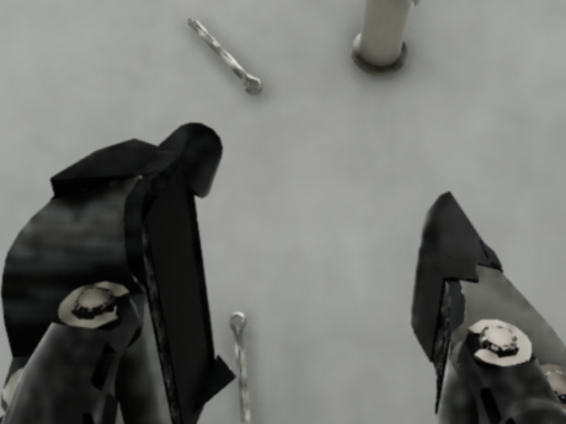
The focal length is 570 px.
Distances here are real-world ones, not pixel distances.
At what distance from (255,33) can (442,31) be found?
0.302ft

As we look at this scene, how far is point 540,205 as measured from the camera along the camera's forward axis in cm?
23.9

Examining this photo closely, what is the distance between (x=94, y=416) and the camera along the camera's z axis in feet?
0.214

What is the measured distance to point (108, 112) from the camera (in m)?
0.264

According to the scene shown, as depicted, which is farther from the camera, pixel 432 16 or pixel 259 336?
pixel 432 16

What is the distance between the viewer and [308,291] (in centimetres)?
22.9

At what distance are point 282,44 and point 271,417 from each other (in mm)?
168

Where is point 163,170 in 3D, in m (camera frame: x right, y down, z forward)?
(-0.020, -0.007, 0.096)

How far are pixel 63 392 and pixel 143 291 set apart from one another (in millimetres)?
24

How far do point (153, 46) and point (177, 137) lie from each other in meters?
0.193

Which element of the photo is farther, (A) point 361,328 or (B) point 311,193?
(B) point 311,193

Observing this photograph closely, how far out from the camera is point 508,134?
25.3 cm

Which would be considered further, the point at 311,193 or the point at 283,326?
the point at 311,193

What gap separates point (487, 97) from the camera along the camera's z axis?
0.261 m

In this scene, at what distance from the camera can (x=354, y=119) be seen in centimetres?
25.9

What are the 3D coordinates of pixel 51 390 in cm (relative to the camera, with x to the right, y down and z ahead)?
(-2.5, 1.9, 6.4)

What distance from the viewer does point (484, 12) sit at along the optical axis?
279 mm
